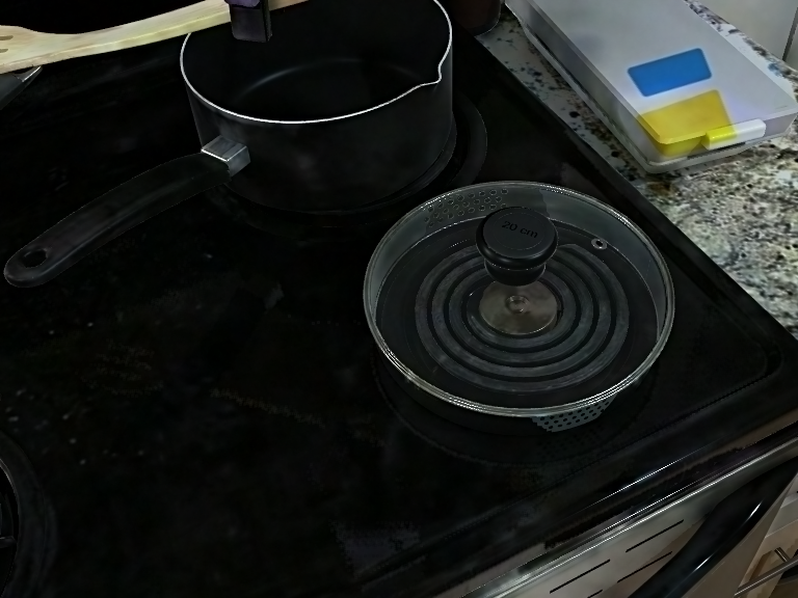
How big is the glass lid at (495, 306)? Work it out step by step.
Actual span ≈ 20.2 cm
Endpoints: (363, 296), (673, 320)
Span in the image = √((673 - 363)² + (320 - 296)²) = 311 px
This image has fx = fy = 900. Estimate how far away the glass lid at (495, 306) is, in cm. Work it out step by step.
Distance = focal length · actual span / span in the image = 900 · 20.2 / 311 = 58.5 cm
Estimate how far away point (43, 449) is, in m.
0.576
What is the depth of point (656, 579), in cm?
56.7
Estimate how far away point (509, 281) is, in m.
0.571
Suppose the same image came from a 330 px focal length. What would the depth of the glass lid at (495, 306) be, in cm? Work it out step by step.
Distance = focal length · actual span / span in the image = 330 · 20.2 / 311 = 21.4 cm
